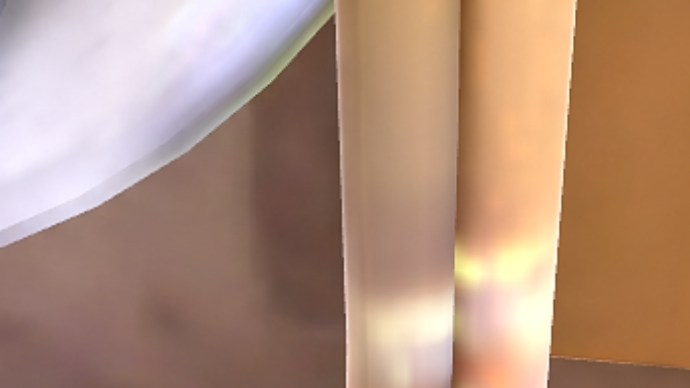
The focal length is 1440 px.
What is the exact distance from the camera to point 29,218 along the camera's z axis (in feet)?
0.345

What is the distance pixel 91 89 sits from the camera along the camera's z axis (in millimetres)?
106

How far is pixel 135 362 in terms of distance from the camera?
192 millimetres

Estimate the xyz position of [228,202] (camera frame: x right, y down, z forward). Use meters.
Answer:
(-0.014, 0.001, 0.176)

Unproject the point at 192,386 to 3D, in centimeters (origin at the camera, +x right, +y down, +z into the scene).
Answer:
(-2.0, 2.6, 19.3)

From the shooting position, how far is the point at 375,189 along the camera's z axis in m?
0.062

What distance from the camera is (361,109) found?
0.198 ft

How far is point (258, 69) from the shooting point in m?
0.095

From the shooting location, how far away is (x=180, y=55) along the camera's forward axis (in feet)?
0.328

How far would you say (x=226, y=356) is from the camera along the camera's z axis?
0.189 m

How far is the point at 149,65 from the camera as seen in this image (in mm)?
102

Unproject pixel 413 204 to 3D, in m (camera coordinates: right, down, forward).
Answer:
(0.003, 0.000, 0.062)
